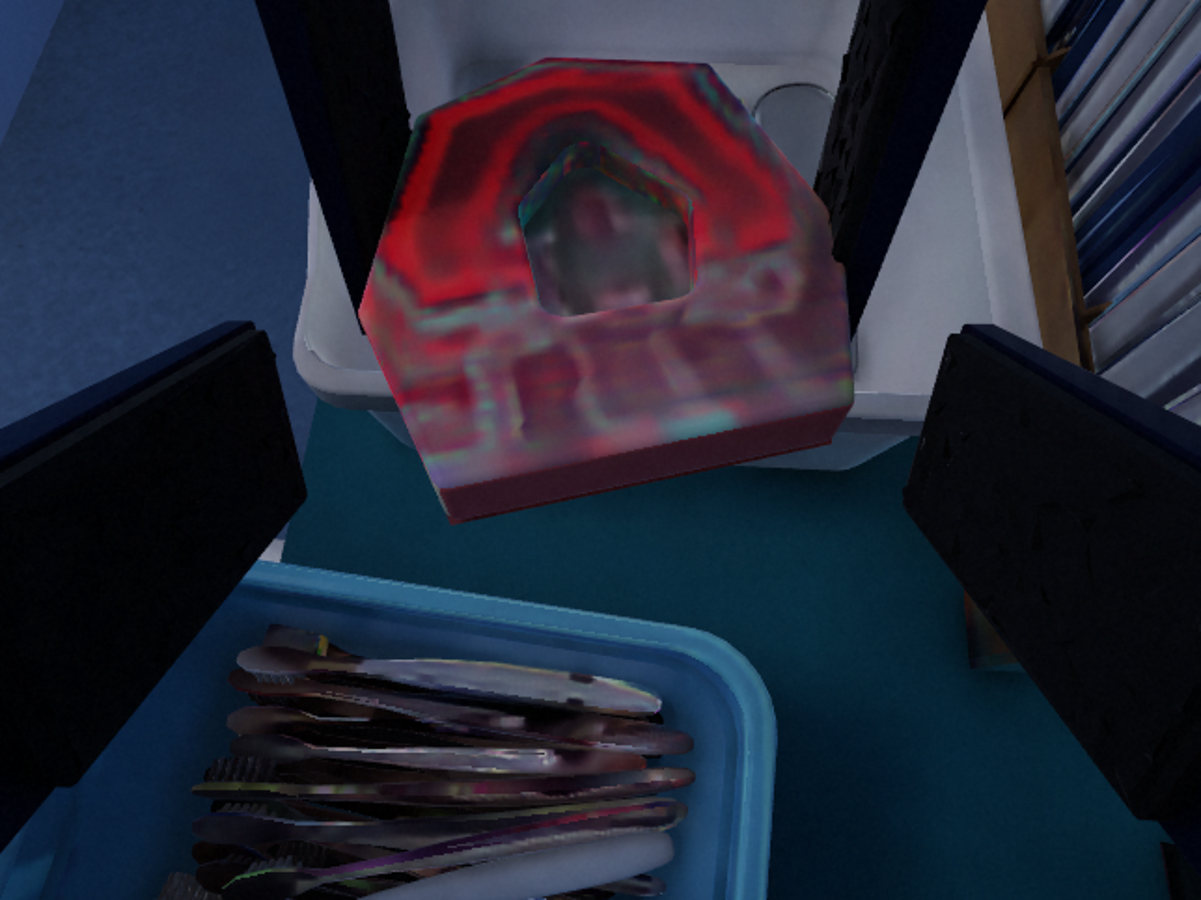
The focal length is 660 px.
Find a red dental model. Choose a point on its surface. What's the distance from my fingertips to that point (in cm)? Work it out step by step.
Where the fingertips would meet: pixel (601, 419), depth ~ 9.1 cm
Red dental model: pixel (530, 300), depth ~ 9.4 cm
Ahead = object depth - fingertip depth = 9.4 - 9.1 = 0.3 cm
Right of the fingertips ~ -1.0 cm
Down from the fingertips ~ -1.8 cm
Straight-line distance = sqrt(ahead**2 + right**2 + down**2) = sqrt(0.3**2 + (-1.0)**2 + (-1.8)**2) = 2.1 cm
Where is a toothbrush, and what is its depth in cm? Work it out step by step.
Position in the image: (614, 735)
Edges: (227, 681), (693, 744)
Size in the image = sqrt((693 - 227)**2 + (744 - 681)**2) = 470 px
Physical size ~ 18.5 cm
Depth = focal length * physical size / size in the image = 660 * 18.5 / 470 = 26.0 cm
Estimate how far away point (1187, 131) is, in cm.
22.6
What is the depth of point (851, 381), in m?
0.09
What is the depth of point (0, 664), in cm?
4.9
